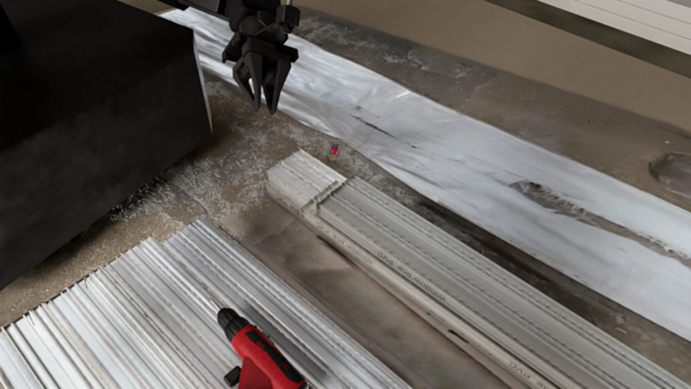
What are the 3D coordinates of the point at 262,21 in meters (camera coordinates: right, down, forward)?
(-0.124, -0.256, 0.611)

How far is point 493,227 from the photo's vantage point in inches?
33.29

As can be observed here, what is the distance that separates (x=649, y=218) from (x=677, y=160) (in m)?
0.266

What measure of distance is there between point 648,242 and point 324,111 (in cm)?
79.0

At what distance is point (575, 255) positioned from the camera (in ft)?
2.668

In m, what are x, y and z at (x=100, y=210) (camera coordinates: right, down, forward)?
(-0.449, 0.029, 0.755)

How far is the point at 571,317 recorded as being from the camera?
60.1 centimetres

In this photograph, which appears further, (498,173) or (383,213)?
(498,173)

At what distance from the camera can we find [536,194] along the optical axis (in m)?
0.925

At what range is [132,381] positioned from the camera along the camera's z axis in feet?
1.853

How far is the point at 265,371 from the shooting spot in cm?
54.6

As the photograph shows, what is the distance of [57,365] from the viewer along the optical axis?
1.894 ft

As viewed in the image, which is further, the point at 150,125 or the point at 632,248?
the point at 632,248

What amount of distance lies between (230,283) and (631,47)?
1.612 metres

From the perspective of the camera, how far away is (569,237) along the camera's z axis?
2.787 ft

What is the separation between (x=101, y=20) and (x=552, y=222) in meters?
1.027

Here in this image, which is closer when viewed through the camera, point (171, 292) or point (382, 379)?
point (382, 379)
